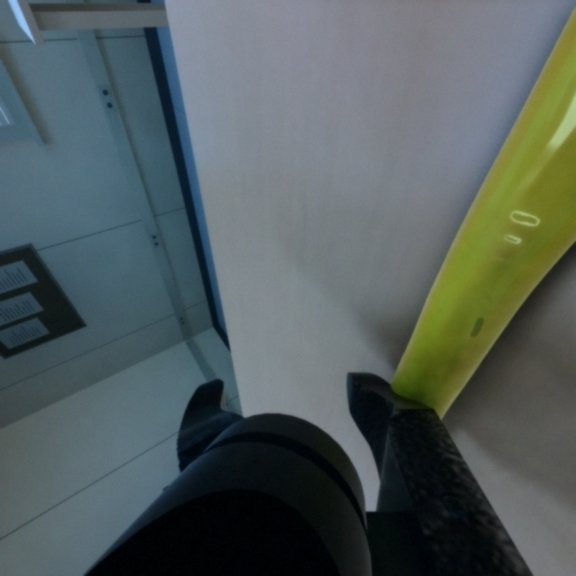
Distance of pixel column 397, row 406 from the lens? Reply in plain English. The depth of pixel column 397, row 406 is 2.5 in.
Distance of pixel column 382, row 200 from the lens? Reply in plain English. The depth of pixel column 382, row 200 is 2.9 in.
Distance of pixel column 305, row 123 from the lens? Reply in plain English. The depth of pixel column 305, row 123 is 3.4 in.
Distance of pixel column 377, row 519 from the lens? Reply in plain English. The depth of pixel column 377, row 519 is 1.8 in.
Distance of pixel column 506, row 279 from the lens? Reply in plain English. The depth of pixel column 506, row 279 is 1.7 in.
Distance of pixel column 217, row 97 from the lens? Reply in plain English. The depth of pixel column 217, row 97 is 4.8 in.
